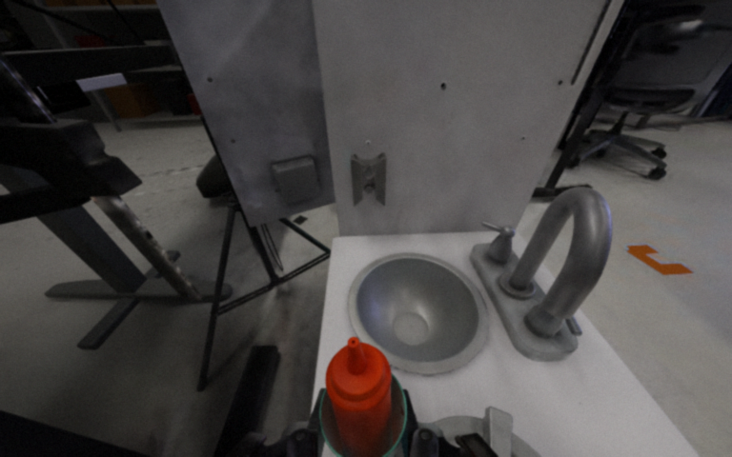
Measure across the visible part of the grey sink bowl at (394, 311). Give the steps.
Physical size ~ 16.1 cm
Edge pixels: (363, 268), (474, 357)
Size in the image = sqrt((474 - 363)**2 + (357 - 268)**2) = 142 px
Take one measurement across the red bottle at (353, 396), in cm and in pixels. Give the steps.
Physical size ~ 3.2 cm
Edge pixels: (329, 397), (390, 396)
Size in the image = sqrt((390 - 329)**2 + (397 - 396)**2) = 61 px
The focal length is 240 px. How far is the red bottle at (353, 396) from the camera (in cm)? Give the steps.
Depth = focal length * physical size / size in the image = 240 * 3.2 / 61 = 12.6 cm
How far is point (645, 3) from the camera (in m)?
0.820
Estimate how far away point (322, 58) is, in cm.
24.6
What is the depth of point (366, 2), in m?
0.221
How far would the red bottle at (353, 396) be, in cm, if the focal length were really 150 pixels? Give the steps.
Depth = focal length * physical size / size in the image = 150 * 3.2 / 61 = 7.9 cm
